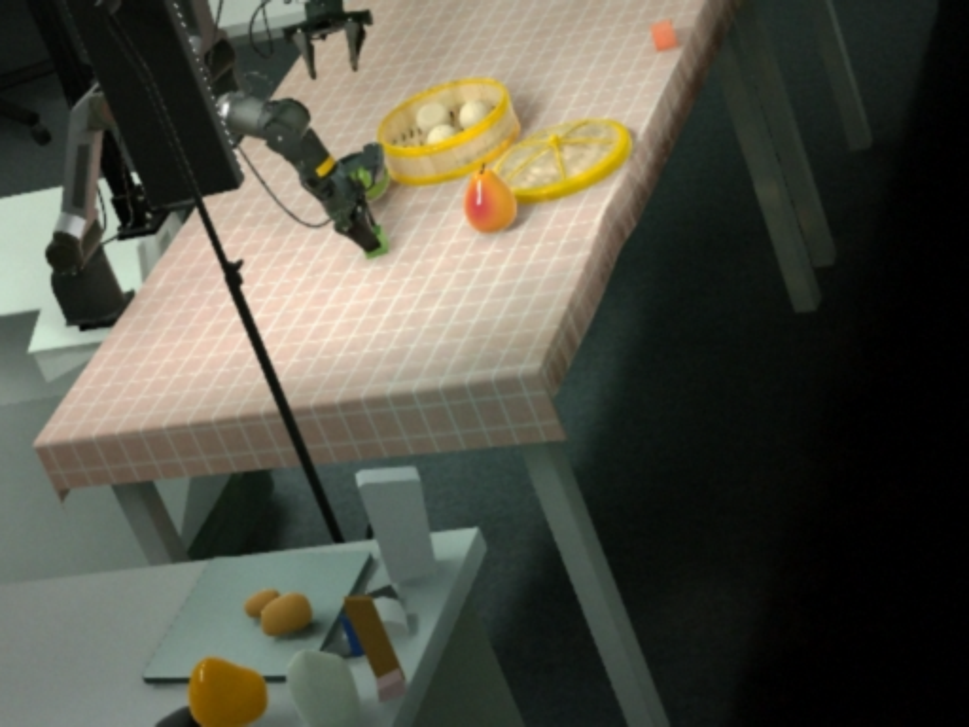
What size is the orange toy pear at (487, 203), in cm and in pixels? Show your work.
Actual size: about 8.2 cm
Edge pixels: (469, 185), (509, 225)
Apparent size = sqrt((509 - 469)^2 + (225 - 185)^2) = 57 px
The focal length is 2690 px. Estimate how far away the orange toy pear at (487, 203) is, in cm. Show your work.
Depth = focal length * actual size / apparent size = 2690 * 8.2 / 57 = 387.0 cm
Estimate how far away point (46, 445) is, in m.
3.885
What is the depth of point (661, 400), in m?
4.904
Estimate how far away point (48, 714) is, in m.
3.307
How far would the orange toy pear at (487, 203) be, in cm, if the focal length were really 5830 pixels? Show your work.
Depth = focal length * actual size / apparent size = 5830 * 8.2 / 57 = 838.7 cm
